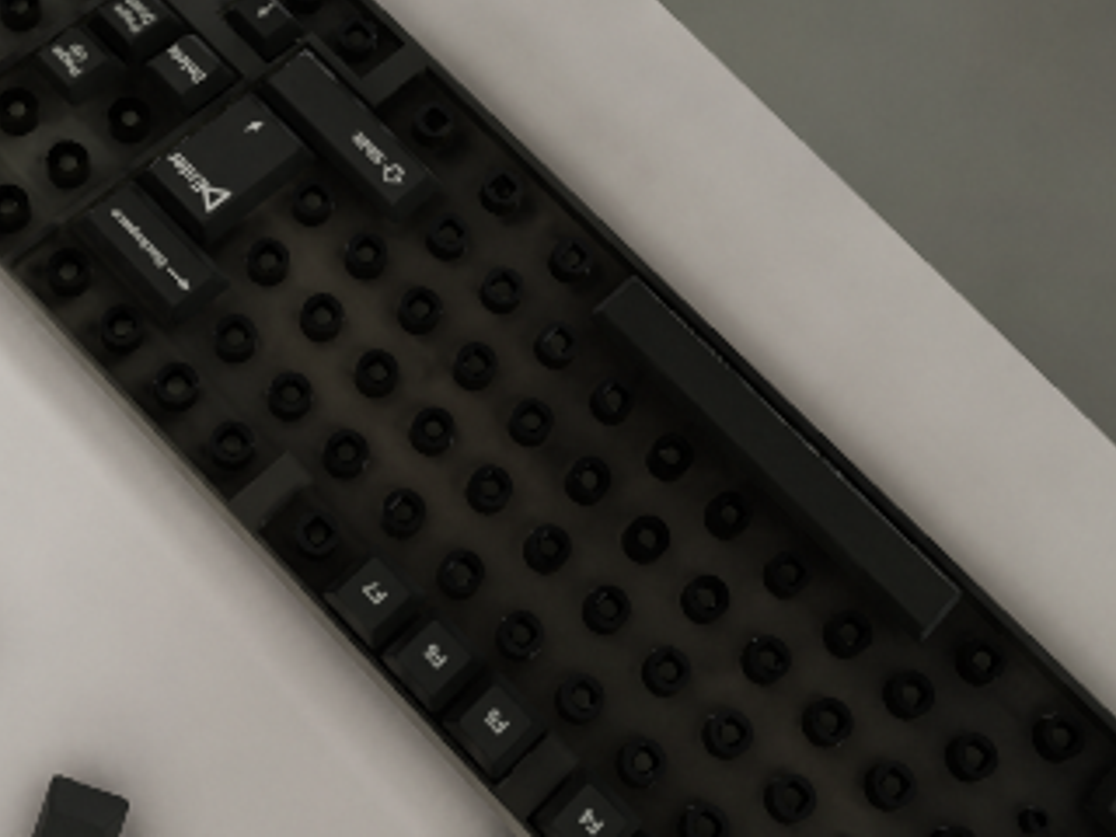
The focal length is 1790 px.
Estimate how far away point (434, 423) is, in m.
0.445
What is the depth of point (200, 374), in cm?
44.5
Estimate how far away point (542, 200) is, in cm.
48.2
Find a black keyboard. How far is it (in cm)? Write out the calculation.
Location: (78, 8)
Endpoints: (269, 569), (603, 223)
Size in the image = √((603 - 269)² + (569 - 223)²) = 481 px
Real size ≈ 12.8 cm
Depth = focal length × real size / size in the image = 1790 × 12.8 / 481 = 47.6 cm
